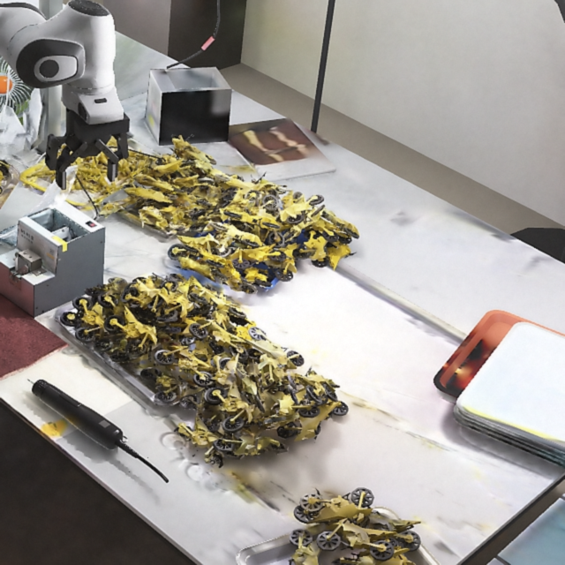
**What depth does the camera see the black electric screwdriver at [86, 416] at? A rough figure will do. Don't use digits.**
two hundred twelve centimetres

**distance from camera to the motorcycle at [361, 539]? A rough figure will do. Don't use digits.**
one hundred ninety-two centimetres

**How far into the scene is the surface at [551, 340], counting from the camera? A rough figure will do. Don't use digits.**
two hundred forty-four centimetres

